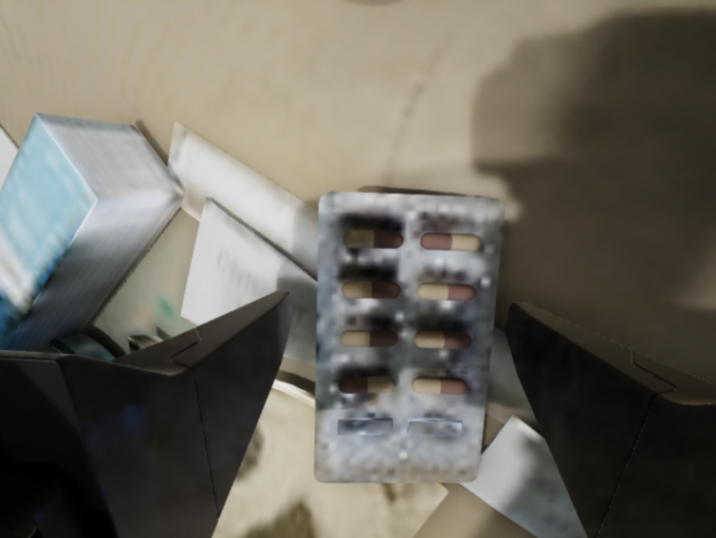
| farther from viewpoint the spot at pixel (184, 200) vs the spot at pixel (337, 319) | spot at pixel (184, 200) |
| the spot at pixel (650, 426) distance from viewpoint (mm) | 59 |
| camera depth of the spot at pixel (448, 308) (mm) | 125 |
